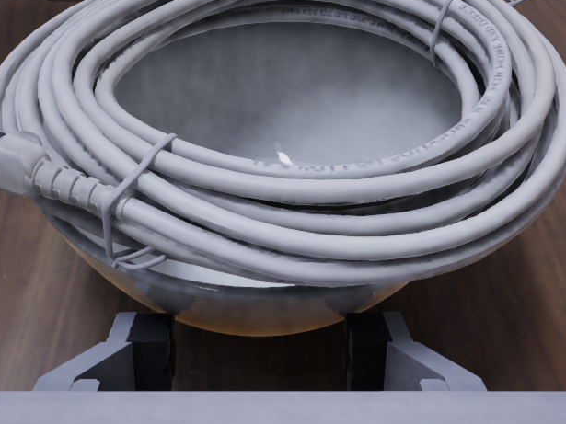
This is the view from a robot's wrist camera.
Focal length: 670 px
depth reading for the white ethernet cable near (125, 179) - 5.5 inches.
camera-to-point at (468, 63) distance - 8.2 inches.
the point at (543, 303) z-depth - 9.8 inches.
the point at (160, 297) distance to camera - 6.4 inches.
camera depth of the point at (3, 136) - 5.7 inches.
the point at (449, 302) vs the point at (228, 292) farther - The point at (449, 302).
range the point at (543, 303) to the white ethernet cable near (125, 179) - 6.9 inches.
